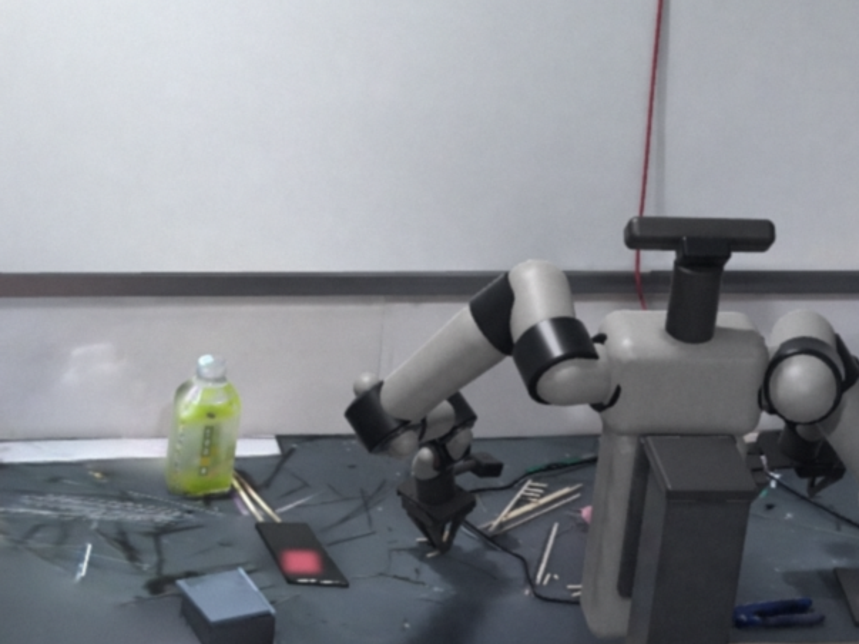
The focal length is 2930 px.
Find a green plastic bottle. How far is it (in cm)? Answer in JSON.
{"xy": [217, 408], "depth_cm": 414.9}
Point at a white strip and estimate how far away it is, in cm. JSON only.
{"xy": [140, 449], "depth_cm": 430.8}
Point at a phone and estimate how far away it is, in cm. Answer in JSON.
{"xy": [289, 557], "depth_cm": 406.7}
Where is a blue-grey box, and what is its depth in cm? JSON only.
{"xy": [225, 601], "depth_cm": 386.1}
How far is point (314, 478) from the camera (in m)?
4.29
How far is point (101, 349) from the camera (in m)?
4.27
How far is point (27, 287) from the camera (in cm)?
418.9
